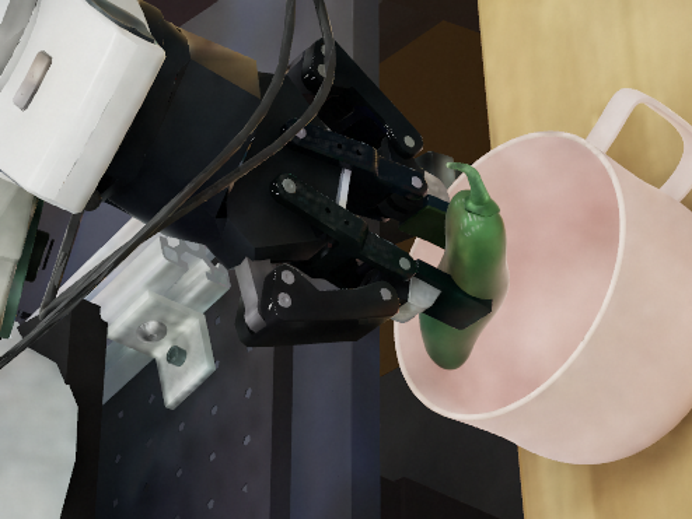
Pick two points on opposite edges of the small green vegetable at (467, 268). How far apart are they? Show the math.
Actual size ≈ 3.0 cm
Endpoints: (438, 263), (509, 276)
Size in the image = √((509 - 438)² + (276 - 263)²) = 72 px
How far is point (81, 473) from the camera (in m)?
1.021
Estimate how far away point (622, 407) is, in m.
0.844
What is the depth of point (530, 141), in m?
0.882
